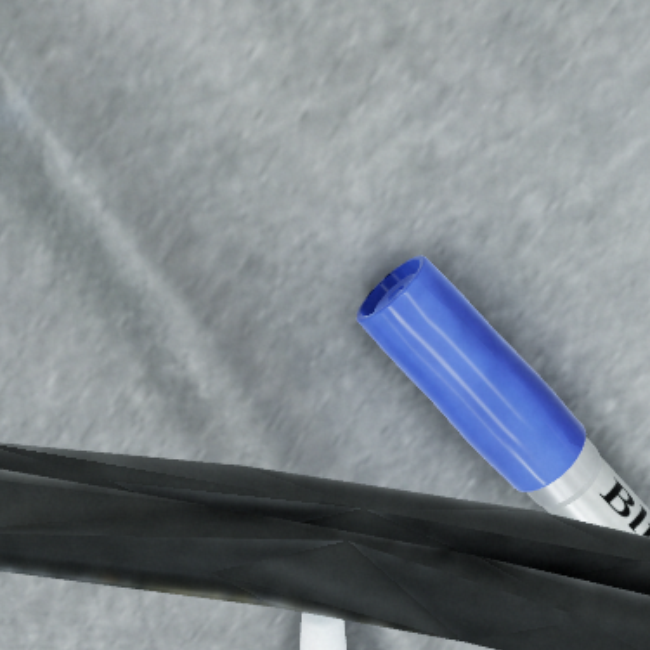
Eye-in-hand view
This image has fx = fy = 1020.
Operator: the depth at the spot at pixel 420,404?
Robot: 7.4 inches
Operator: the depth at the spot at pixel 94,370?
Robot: 7.4 inches
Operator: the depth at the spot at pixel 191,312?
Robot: 7.0 inches
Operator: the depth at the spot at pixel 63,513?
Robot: 1.9 inches
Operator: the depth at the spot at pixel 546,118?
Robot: 6.7 inches
